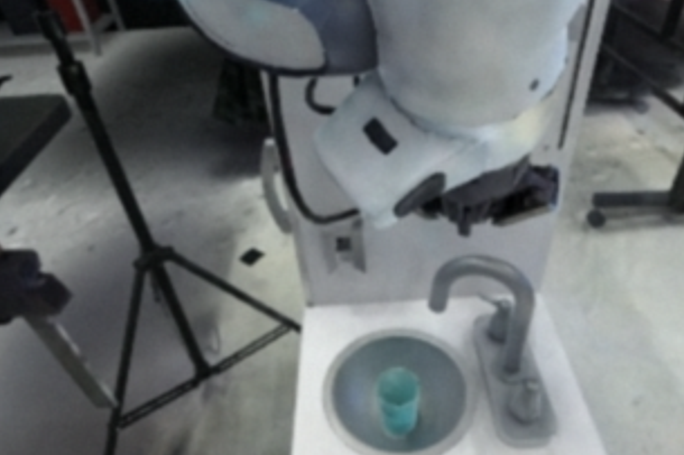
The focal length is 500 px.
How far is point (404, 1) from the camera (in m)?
0.169
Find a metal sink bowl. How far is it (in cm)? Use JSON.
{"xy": [350, 393], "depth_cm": 58.4}
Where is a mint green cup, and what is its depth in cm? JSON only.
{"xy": [398, 411], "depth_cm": 52.9}
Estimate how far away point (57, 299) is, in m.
0.335
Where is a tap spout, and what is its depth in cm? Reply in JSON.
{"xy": [516, 281], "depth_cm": 44.9}
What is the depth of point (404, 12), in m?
0.174
